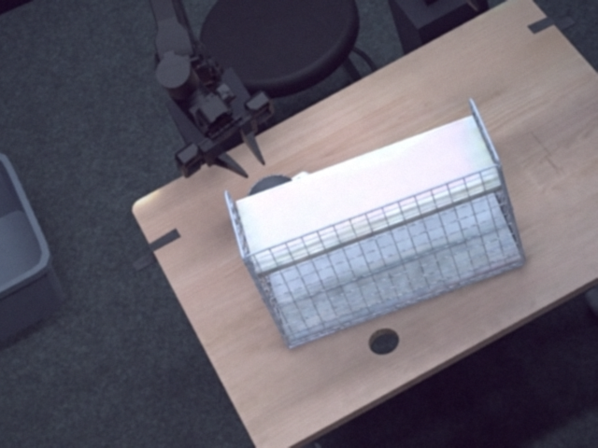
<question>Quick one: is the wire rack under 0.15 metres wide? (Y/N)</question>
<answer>N.</answer>
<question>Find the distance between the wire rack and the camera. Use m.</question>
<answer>Roughly 2.34 metres.</answer>
